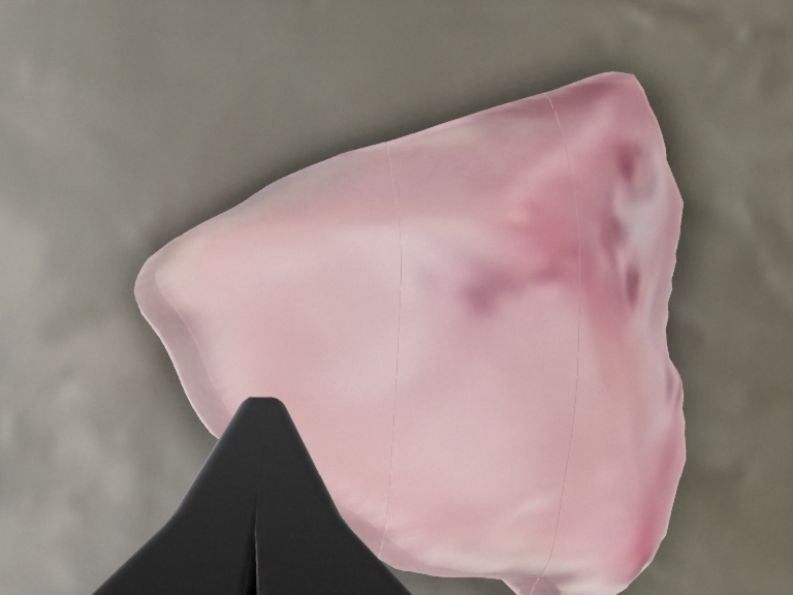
1. State the distance between the gripper fingertips and pixel column 487, row 514. (in mm) Answer in JSON.
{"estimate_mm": 59}
2. How much left-right adjustment before the fingers are lined up with pixel column 310, row 408? (in mm) Answer in JSON. Positive means right.
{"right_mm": 7}
3. If you want to line up with pixel column 645, row 475, is it a left or a right move? Answer in JSON.
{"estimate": "right"}
4. how far ahead of the gripper tips is pixel column 645, row 475 along its axis
(in mm) Answer in JSON.
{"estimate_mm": 29}
5. If we only count the gripper's forward direction, how far is pixel column 310, row 408 from the fingertips? (in mm) Answer in JSON.
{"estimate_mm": 35}
